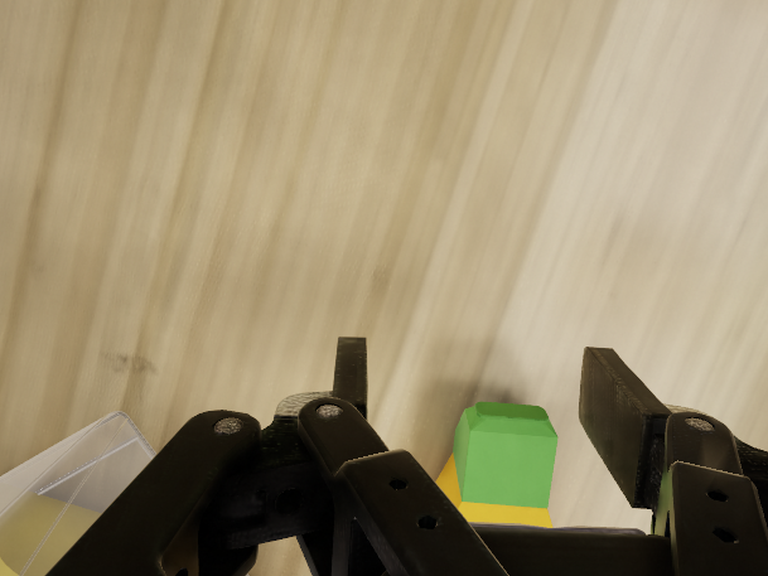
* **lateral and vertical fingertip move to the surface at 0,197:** left 17.3 cm and up 3.5 cm
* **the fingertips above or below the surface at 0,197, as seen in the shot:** below
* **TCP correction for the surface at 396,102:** left 1.9 cm and up 7.1 cm
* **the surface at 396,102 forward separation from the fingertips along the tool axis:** 7.6 cm
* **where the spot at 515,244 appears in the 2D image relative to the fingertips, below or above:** above
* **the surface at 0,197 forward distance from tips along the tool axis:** 7.9 cm
